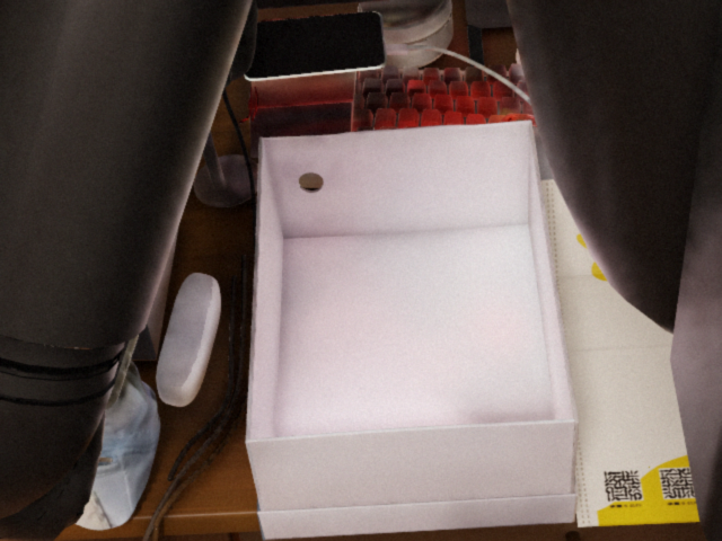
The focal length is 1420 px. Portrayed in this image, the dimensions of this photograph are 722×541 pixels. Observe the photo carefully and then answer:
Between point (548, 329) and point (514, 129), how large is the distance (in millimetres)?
151

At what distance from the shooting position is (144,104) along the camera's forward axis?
427 mm

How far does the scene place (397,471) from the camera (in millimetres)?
872

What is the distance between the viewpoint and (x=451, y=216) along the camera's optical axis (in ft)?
3.560

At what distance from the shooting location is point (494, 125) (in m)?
1.018

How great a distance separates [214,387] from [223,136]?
0.268 meters

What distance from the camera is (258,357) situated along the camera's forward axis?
0.914m

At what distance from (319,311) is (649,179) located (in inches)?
23.31

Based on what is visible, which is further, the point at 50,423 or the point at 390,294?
the point at 390,294

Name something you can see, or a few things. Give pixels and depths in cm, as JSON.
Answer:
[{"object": "white open shoebox", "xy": [380, 316], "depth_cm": 104.3}, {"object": "white oblong case", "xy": [175, 372], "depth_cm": 96.5}, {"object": "phone", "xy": [289, 58], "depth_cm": 109.8}, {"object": "white cable", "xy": [405, 50], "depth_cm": 112.1}]

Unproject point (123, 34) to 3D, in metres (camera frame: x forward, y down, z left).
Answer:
(0.415, -0.069, 0.070)

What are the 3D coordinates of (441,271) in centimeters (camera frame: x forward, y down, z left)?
(106.8, 0.0, -6.1)

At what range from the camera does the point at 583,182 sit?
50.5 centimetres

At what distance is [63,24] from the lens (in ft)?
1.355

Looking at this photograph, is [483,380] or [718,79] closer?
[718,79]

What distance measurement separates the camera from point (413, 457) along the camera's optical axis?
0.861 meters

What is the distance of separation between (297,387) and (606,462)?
222mm

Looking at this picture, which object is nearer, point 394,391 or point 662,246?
point 662,246
